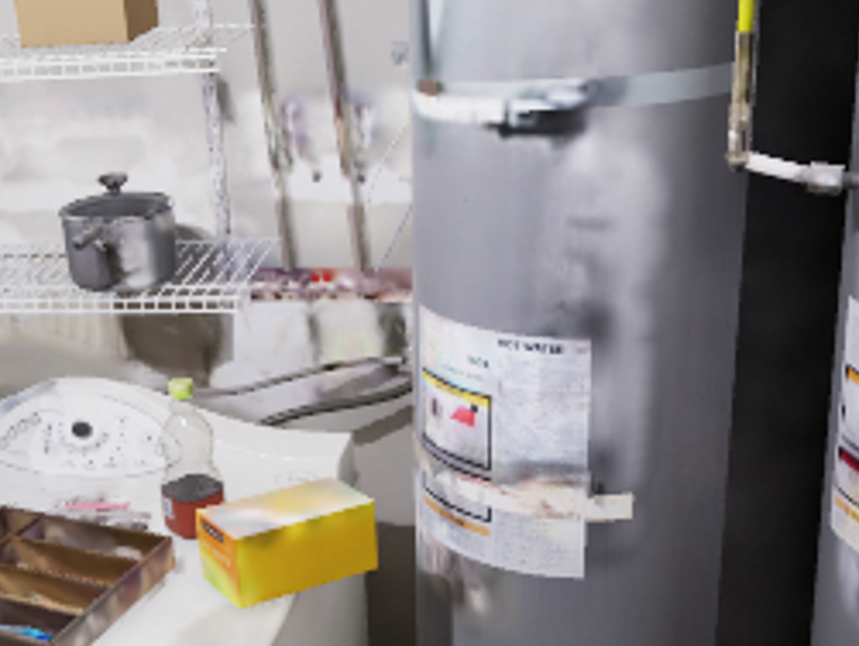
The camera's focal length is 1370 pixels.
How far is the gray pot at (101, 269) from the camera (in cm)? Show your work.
Actual size ≈ 17.4 cm
Edge pixels: (69, 259), (178, 245)
Size in pixels = √((178 − 69)² + (259 − 245)²) = 110 px
Depth = focal length × actual size ÷ size in pixels = 1370 × 17.4 ÷ 110 = 216.7 cm
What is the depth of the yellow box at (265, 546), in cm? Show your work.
Actual size ≈ 25.2 cm
Edge pixels: (199, 564), (374, 518)
Size in pixels = √((374 − 199)² + (564 − 518)²) = 181 px
Depth = focal length × actual size ÷ size in pixels = 1370 × 25.2 ÷ 181 = 190.7 cm
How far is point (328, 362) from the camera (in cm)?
249.0
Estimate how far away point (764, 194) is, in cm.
223.0
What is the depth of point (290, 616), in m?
1.874
